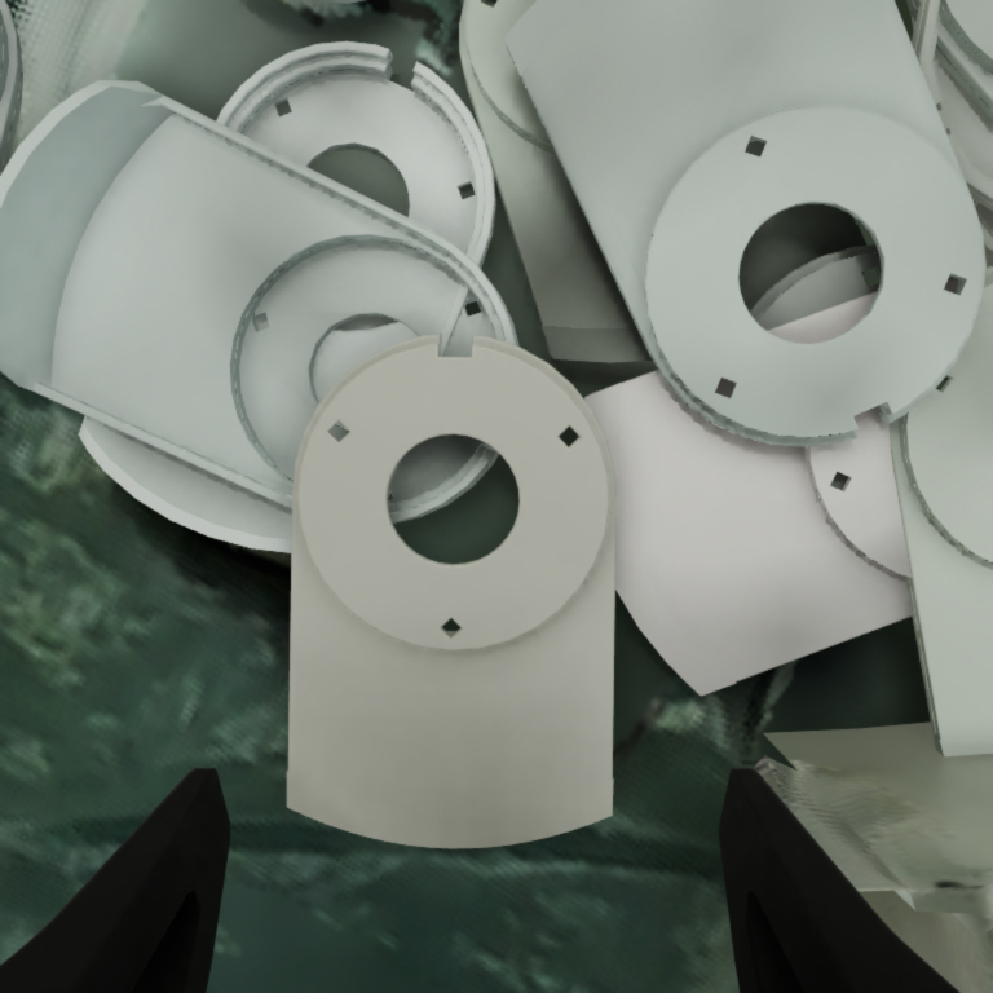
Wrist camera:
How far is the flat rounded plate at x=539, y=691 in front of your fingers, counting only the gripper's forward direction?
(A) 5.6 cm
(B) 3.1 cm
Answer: (B) 3.1 cm
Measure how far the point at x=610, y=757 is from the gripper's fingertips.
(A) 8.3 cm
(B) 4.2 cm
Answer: (B) 4.2 cm
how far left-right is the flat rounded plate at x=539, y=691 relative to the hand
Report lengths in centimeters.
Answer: 1.0 cm to the right.
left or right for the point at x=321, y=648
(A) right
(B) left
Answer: (B) left
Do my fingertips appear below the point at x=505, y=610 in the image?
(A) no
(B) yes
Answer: (B) yes
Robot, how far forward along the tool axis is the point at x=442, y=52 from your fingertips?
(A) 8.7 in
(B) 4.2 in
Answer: (B) 4.2 in
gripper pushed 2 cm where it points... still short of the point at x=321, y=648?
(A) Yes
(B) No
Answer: (A) Yes
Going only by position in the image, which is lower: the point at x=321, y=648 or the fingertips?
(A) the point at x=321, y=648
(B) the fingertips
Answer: (B) the fingertips
